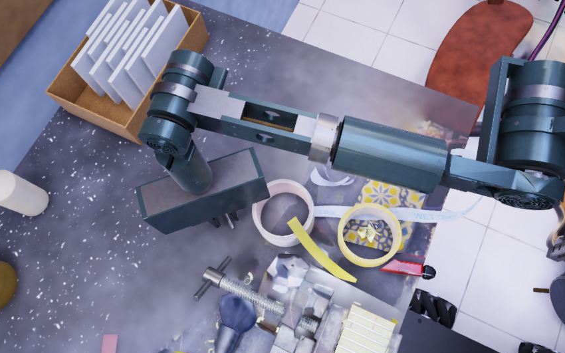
- what is distance of the yellow masking tape roll at (381, 209) to the camera
A: 0.08 meters
B: 0.16 meters
C: 0.32 meters
D: 0.64 meters
- D
- Compute the depth of pixel (498, 32) in camera coordinates.
A: 1.42 meters
B: 0.68 meters
- A
- Estimate how far from the lens pixel (92, 2) is.
A: 0.82 meters
B: 0.50 meters
- A
- Depth to pixel (228, 8), please.
A: 0.62 meters
B: 1.31 meters
C: 0.43 meters
D: 0.90 meters
- B
- How far is the yellow masking tape roll at (381, 209) away from pixel (542, 202)?
A: 0.26 meters
B: 0.17 meters
- A
- what is distance between pixel (498, 32) and pixel (520, 178)
A: 1.23 meters
B: 2.07 meters
C: 3.48 meters
- A
- Depth of pixel (489, 133) from the viewer?
A: 0.41 meters
B: 0.63 meters
- A
